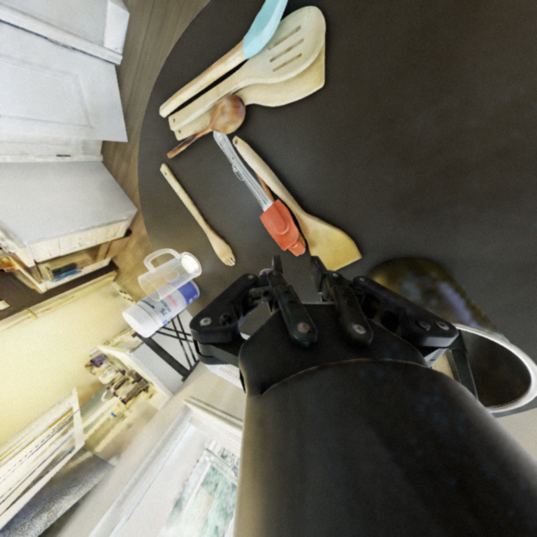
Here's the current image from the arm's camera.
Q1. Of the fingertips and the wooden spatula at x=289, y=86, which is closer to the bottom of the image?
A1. The fingertips.

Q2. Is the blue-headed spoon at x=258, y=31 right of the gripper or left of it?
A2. left

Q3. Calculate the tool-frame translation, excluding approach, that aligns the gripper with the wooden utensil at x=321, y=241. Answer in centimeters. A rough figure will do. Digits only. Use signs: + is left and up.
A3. -8, -3

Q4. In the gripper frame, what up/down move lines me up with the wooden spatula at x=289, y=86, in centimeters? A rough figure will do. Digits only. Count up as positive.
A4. +19

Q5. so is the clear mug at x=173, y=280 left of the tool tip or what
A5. Yep.

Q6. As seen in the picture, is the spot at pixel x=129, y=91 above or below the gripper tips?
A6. Above.

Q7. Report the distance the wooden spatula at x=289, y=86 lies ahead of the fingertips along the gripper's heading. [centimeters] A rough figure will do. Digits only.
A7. 17

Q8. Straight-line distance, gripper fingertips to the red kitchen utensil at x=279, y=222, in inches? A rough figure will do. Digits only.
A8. 6

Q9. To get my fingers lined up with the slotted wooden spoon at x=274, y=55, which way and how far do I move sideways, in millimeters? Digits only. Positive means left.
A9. +19

